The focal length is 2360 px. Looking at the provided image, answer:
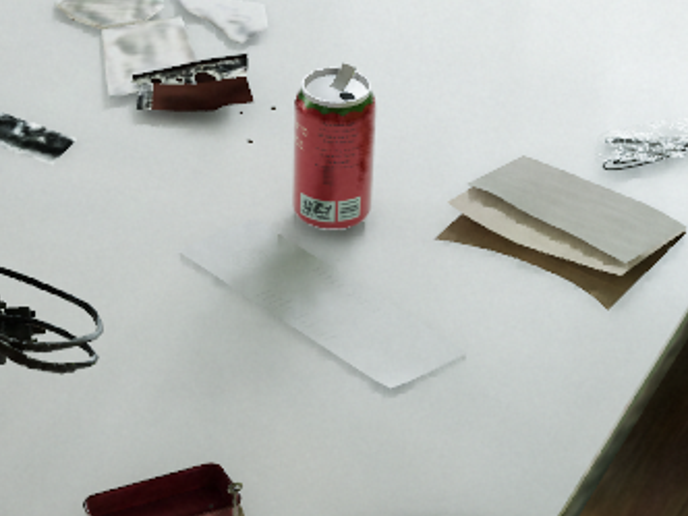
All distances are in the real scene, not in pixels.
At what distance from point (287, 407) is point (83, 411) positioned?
0.149 metres

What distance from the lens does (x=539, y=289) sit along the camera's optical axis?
1.877m

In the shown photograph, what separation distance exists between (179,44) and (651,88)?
0.432 m

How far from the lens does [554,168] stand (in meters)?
2.018

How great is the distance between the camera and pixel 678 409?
2.946 meters

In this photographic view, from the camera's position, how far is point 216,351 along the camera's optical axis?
179.6cm

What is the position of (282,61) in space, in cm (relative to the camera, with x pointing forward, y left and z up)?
(215.9, 5.6, 17.9)

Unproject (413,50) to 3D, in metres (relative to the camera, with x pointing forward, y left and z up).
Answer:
(2.183, -0.064, 0.191)

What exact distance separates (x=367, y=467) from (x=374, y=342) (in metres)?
0.146

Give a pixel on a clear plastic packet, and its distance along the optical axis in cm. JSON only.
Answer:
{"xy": [684, 144], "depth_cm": 204.6}

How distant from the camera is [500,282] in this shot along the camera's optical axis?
1.883m

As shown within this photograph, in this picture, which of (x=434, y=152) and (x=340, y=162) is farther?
(x=434, y=152)

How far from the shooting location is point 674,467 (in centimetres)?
285.3

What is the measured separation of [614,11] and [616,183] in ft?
0.995

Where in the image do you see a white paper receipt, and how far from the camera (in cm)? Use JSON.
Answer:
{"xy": [330, 322], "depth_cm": 182.8}

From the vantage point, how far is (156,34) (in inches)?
86.00

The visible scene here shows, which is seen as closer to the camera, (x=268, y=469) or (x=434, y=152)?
(x=268, y=469)

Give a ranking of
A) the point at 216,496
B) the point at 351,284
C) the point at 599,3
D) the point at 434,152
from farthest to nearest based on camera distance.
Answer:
the point at 599,3
the point at 434,152
the point at 351,284
the point at 216,496

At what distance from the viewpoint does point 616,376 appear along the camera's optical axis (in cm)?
178.7
